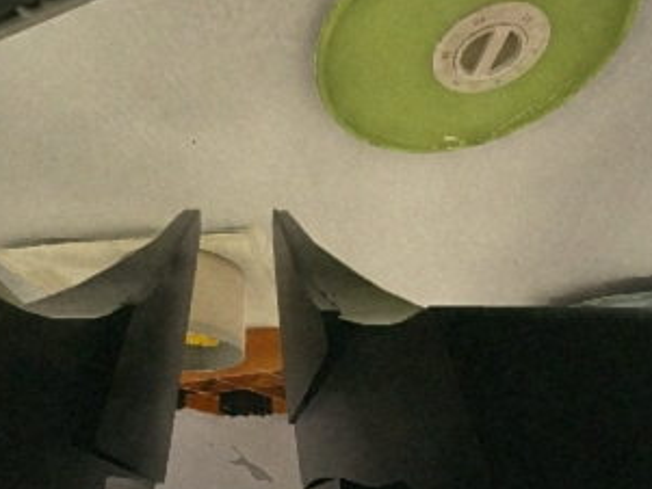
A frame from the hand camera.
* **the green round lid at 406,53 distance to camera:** 0.17 meters
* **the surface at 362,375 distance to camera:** 0.06 meters
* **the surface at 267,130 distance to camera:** 0.21 meters
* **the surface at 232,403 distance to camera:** 0.61 meters
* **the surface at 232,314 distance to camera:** 0.31 meters
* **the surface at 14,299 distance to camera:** 0.37 meters
